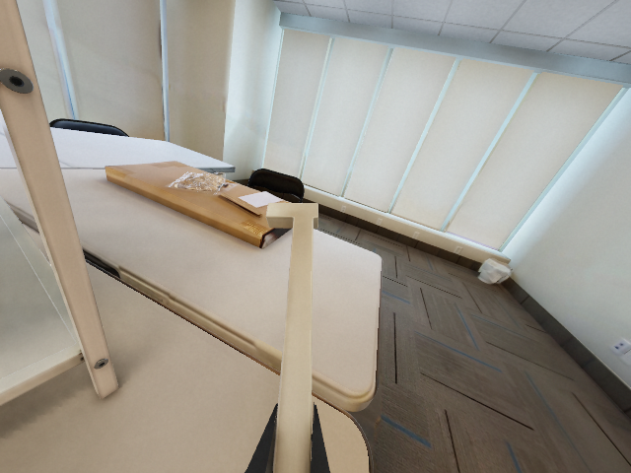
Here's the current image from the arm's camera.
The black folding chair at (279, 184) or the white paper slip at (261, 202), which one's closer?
white paper slip

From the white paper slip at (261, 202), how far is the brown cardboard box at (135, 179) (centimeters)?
44.4

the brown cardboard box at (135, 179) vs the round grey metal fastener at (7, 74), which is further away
brown cardboard box

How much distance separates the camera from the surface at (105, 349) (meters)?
0.211

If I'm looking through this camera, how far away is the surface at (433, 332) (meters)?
1.604

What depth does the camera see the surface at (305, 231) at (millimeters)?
150

